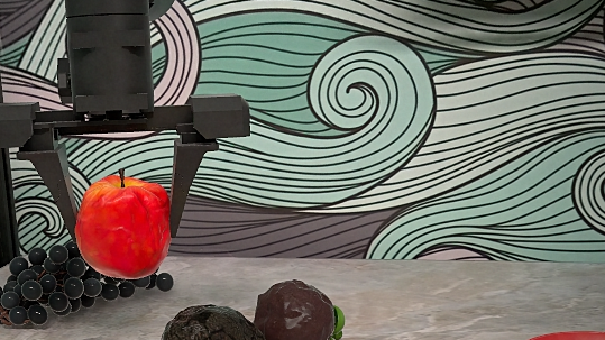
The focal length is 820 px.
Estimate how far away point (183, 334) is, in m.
0.54
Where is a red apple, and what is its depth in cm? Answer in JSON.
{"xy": [137, 227], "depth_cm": 56.9}
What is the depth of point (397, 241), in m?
0.94
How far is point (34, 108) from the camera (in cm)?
56.5
